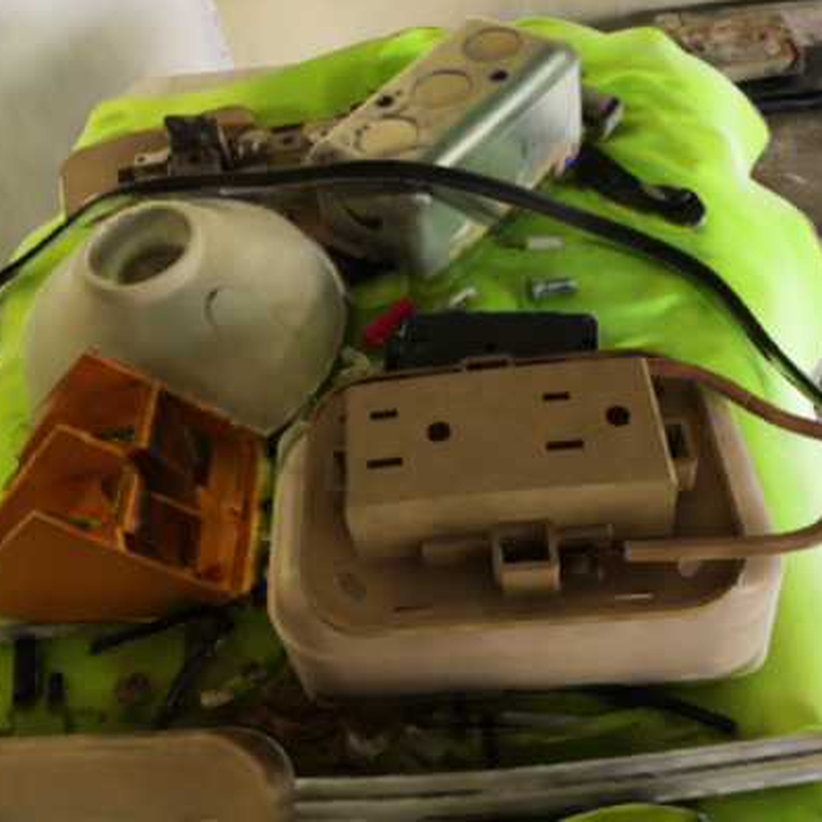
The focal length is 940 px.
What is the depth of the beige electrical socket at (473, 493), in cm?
21.1
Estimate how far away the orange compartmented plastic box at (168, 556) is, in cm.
26.0
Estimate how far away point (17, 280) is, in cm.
37.7
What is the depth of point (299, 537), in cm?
22.0
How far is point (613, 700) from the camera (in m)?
0.228
